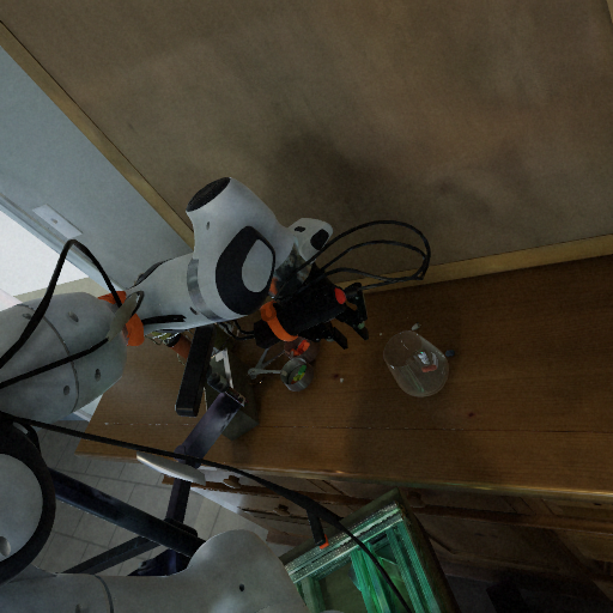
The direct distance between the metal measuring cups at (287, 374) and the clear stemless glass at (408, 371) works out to 35 cm.
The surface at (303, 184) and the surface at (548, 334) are 48 cm apart.
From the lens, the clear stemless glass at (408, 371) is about 91 cm away.
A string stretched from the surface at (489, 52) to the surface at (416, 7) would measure 11 cm.
